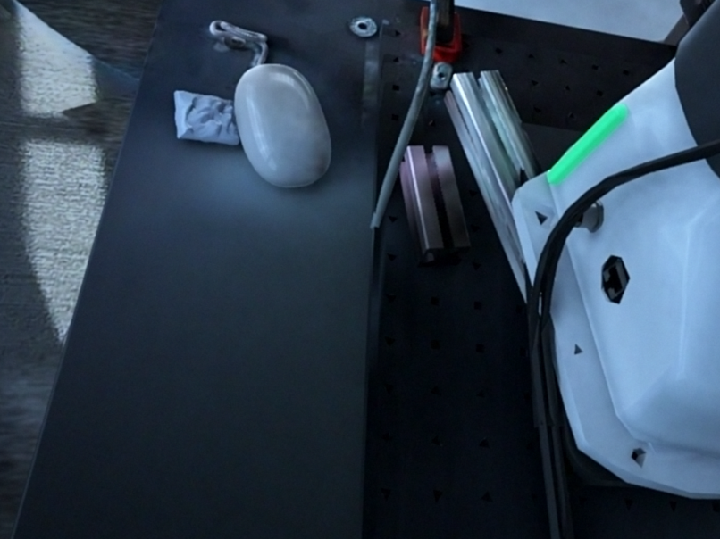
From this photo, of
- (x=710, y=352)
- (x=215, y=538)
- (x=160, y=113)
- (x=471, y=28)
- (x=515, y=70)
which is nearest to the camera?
(x=710, y=352)

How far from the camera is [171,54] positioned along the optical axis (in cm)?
39.8

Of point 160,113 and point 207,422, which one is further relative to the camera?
point 160,113

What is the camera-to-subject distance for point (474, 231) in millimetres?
368

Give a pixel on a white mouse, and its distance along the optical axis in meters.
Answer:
(272, 100), 0.357 meters

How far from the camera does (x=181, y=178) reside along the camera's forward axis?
1.181 feet

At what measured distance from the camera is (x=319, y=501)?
11.69 inches

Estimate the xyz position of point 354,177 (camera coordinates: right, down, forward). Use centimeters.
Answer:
(-0.4, -5.9, 37.9)

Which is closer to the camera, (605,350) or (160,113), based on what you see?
(605,350)

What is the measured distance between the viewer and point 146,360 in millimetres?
313

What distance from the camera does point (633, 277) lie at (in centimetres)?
27.2

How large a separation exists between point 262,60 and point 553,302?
0.811 ft

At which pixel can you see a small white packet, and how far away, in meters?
[209,121], 0.368 meters

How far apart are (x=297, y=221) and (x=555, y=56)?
0.780ft

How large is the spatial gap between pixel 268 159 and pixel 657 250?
0.214 m

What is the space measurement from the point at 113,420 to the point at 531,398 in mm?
212

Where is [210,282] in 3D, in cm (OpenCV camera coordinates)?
(-8.2, 0.7, 33.6)

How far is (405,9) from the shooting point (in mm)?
450

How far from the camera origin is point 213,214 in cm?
35.3
